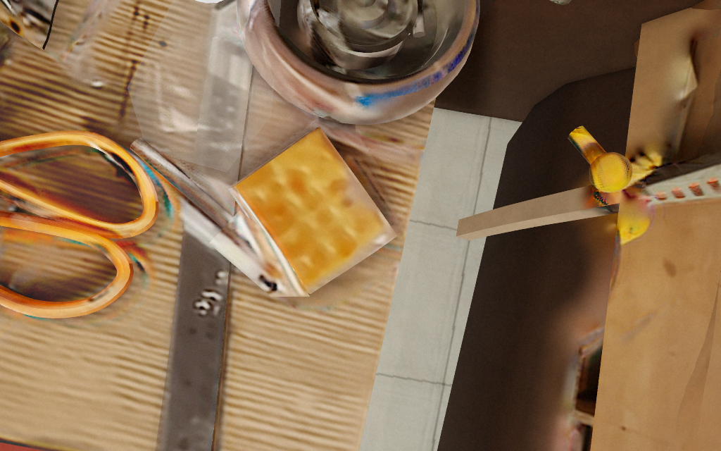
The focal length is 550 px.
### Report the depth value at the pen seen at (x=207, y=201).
0.295 meters

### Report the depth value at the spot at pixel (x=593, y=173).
0.566 meters

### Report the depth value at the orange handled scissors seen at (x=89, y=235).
0.280 meters

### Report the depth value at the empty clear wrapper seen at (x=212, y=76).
0.296 meters

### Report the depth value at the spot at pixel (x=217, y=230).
0.299 meters

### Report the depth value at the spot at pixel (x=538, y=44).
0.834 meters

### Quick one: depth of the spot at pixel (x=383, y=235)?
0.298 meters

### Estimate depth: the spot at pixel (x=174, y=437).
0.277 meters

